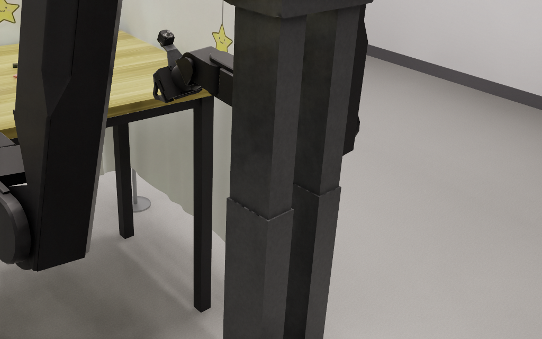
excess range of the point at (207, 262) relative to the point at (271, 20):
119 centimetres.
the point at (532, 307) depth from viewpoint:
202 centimetres.
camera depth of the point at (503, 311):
200 centimetres.
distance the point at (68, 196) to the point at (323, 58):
33 centimetres.
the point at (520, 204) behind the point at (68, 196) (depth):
196 centimetres.
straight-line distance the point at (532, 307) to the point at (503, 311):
11 centimetres.
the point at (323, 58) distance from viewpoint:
74 centimetres.
